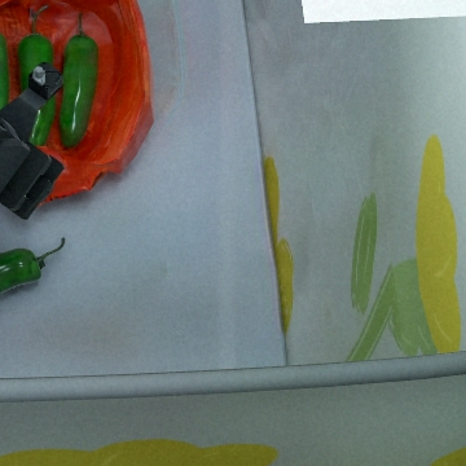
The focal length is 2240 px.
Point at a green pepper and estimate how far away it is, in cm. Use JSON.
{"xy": [80, 64], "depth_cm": 240.3}
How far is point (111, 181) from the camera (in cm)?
240.1
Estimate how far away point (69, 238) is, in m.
2.373
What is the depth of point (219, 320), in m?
2.351
